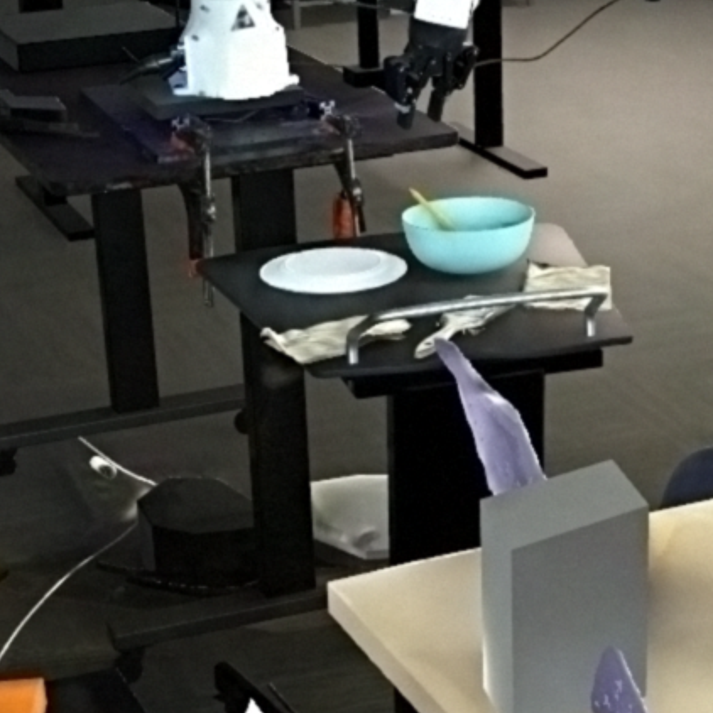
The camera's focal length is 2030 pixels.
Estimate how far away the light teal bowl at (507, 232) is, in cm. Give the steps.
True span ≈ 16.1 cm
Edges: (405, 235), (530, 235)
Span in pixels = 530 - 405 = 125 px
Distance from the camera = focal length * true span / span in pixels = 2030 * 16.1 / 125 = 261.5 cm
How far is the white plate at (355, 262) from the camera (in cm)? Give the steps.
True span ≈ 19.1 cm
Edges: (260, 271), (405, 271)
Span in pixels = 405 - 260 = 145 px
Distance from the camera = focal length * true span / span in pixels = 2030 * 19.1 / 145 = 267.4 cm
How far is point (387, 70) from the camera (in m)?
2.51
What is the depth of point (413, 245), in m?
2.62
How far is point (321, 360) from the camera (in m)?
2.34
